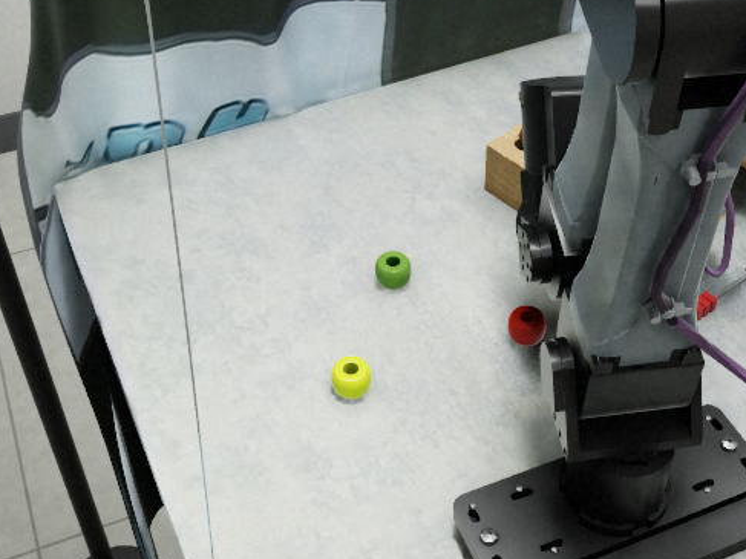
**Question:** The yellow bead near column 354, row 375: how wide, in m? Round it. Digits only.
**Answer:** 0.03

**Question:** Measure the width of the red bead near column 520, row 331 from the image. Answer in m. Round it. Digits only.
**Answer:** 0.03

